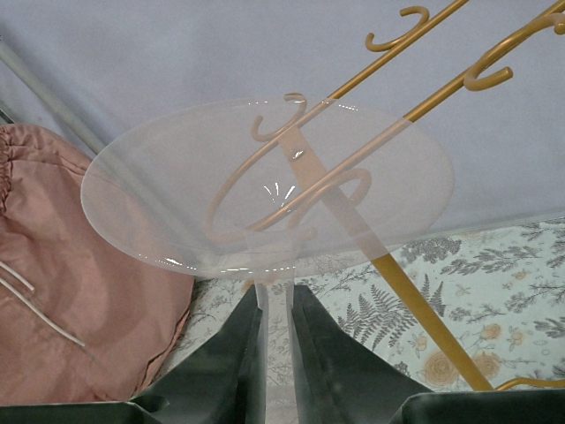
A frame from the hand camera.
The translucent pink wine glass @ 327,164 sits eleven centimetres from the camera.
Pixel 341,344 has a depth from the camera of ten centimetres.
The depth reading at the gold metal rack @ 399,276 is twenty-seven centimetres.
